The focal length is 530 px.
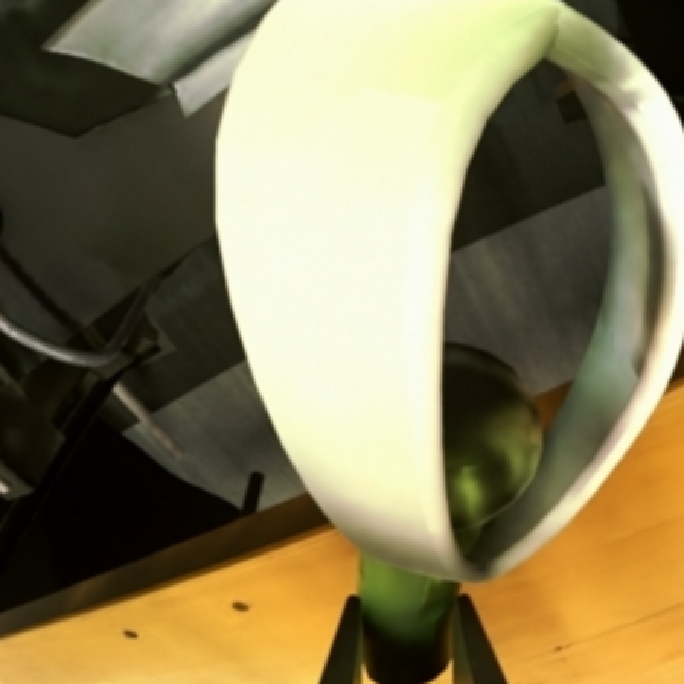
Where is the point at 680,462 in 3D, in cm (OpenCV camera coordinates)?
(12.2, 4.0, 16.0)

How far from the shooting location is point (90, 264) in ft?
0.509

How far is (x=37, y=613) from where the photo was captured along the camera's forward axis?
0.866 ft

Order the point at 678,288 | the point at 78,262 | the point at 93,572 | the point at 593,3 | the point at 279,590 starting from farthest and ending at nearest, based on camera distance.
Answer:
the point at 93,572, the point at 593,3, the point at 279,590, the point at 78,262, the point at 678,288

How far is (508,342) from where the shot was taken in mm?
1100

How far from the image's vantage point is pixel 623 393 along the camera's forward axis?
65 mm

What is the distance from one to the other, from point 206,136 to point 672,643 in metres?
0.330

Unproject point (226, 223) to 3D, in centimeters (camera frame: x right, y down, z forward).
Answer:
(-0.9, -1.0, 4.2)

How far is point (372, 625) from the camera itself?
102mm

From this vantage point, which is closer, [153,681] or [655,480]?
[655,480]

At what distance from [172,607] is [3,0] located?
25.1cm

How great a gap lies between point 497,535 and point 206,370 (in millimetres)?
1143

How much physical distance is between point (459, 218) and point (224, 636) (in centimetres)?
89.0

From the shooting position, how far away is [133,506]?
1.088 metres

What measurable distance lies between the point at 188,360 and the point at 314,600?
40.30 inches

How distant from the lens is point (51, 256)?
0.154 m

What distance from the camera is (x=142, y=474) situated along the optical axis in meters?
1.168

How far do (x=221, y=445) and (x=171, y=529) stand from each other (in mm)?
253

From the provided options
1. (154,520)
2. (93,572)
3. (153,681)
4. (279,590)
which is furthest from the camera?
(154,520)

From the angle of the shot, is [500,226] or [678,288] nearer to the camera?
[678,288]

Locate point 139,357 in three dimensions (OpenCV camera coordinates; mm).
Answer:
(-454, 23, 1131)

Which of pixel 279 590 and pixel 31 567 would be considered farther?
pixel 31 567

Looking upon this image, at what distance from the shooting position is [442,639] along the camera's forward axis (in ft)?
0.350
